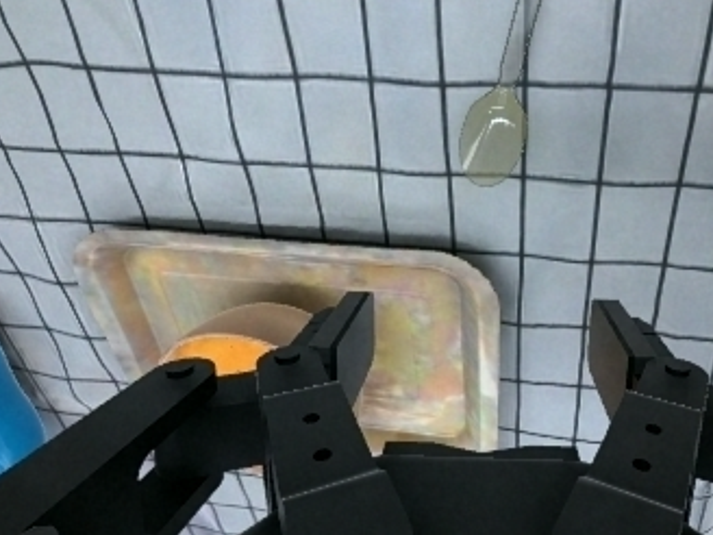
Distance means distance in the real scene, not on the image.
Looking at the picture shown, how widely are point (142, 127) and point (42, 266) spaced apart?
0.144 metres

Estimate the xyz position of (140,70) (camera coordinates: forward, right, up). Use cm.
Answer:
(29.0, -10.4, 10.2)

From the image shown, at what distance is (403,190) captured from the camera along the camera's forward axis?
10.70 inches

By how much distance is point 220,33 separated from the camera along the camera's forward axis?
0.262 meters

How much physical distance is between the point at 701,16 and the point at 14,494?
23.7 cm

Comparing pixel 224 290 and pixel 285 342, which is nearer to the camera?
pixel 285 342

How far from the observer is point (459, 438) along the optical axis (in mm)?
366

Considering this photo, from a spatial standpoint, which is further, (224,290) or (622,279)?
(224,290)

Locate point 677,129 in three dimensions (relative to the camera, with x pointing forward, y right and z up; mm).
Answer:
(201, 144, 61)

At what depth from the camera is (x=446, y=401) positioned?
0.353 m

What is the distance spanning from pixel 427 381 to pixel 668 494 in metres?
0.291

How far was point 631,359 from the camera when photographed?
0.104 metres

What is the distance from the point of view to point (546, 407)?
328mm

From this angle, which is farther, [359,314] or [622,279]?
[622,279]

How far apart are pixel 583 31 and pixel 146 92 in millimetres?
224

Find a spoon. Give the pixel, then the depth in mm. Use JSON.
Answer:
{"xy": [507, 122], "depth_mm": 229}

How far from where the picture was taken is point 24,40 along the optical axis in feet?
1.002

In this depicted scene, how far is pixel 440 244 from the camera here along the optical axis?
28.7 centimetres
